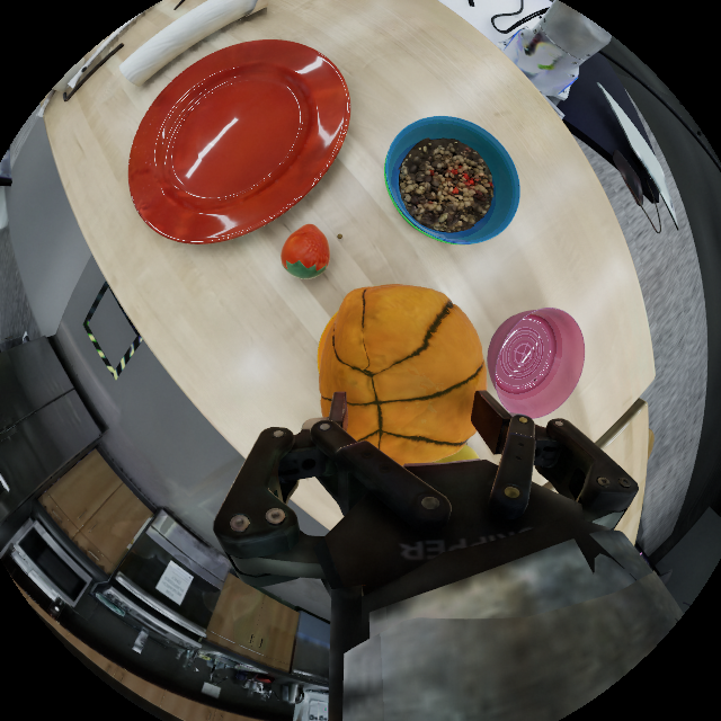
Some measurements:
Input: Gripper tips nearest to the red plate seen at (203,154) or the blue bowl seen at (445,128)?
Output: The blue bowl
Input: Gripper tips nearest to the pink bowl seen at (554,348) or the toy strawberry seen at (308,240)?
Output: The toy strawberry
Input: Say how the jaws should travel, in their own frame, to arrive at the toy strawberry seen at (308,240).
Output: Left 0.072 m, up 0.102 m, forward 0.085 m
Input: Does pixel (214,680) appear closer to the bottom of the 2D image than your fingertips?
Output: Yes
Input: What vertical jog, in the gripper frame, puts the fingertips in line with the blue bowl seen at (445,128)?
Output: Up 0.214 m
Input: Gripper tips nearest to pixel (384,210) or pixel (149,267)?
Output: Pixel (384,210)
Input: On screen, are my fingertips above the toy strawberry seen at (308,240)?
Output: No
